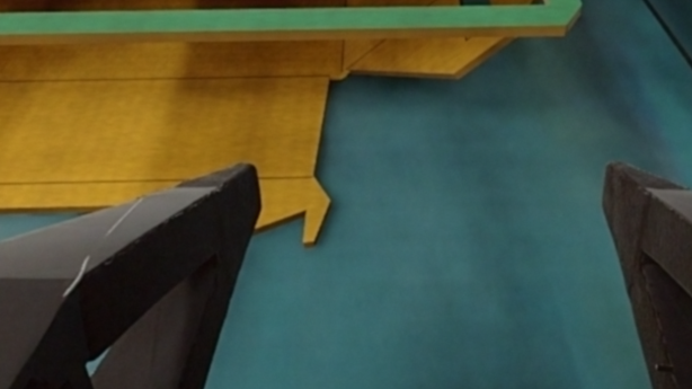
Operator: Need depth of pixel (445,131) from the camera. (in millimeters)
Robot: Around 283 mm.
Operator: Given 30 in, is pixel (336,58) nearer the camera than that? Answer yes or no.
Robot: Yes.
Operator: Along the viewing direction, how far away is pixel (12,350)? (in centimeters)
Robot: Around 8.9 cm.
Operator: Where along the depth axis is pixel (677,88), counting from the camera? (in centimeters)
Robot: Around 29.7 cm.
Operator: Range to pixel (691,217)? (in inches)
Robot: Around 4.8 in.
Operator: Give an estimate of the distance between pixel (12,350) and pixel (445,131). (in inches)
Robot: Around 8.3 in.
